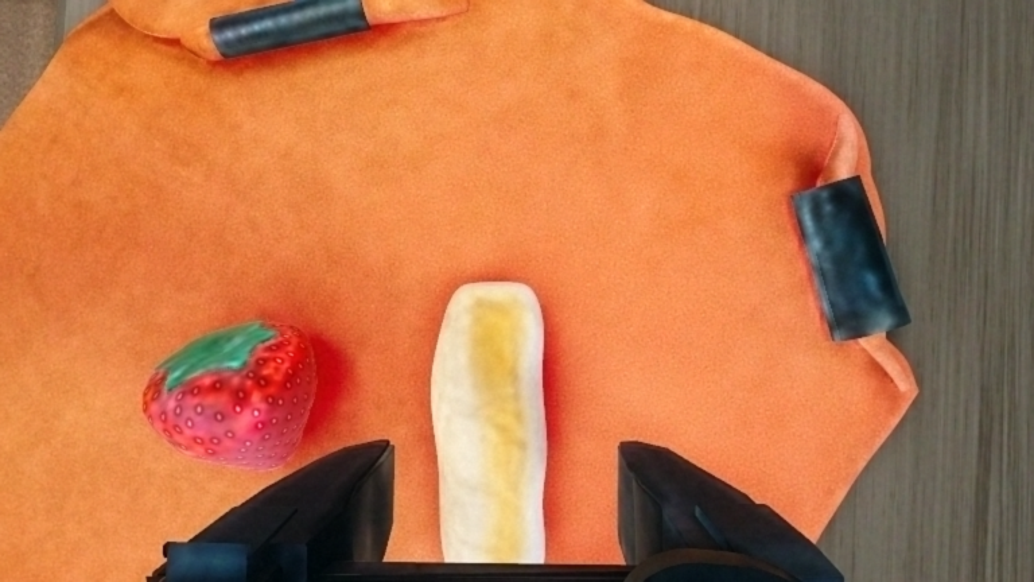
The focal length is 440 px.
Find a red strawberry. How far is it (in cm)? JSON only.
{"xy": [229, 406], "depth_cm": 10.6}
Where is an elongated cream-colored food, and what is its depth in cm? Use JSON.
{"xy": [489, 418], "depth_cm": 12.2}
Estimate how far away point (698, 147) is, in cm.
14.5
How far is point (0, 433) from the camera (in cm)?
14.4
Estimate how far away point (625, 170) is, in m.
0.145
